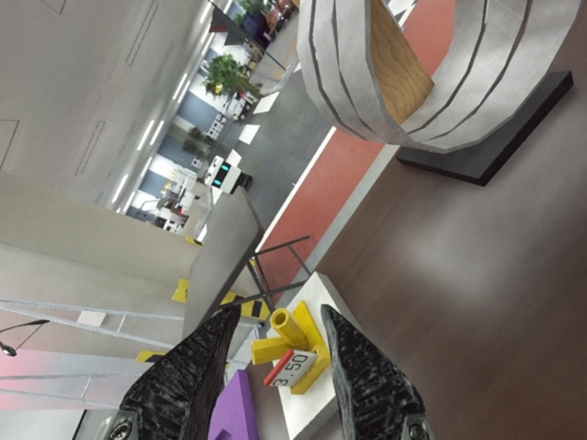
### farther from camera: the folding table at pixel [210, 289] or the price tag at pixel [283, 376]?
the folding table

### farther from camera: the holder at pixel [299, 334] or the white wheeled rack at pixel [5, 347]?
the white wheeled rack

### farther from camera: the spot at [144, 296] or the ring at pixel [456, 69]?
the spot at [144, 296]

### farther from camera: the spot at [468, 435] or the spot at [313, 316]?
the spot at [313, 316]

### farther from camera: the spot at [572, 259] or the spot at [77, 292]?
the spot at [77, 292]

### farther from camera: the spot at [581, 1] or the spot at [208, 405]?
the spot at [581, 1]

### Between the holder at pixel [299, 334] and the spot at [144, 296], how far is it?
164.9 centimetres

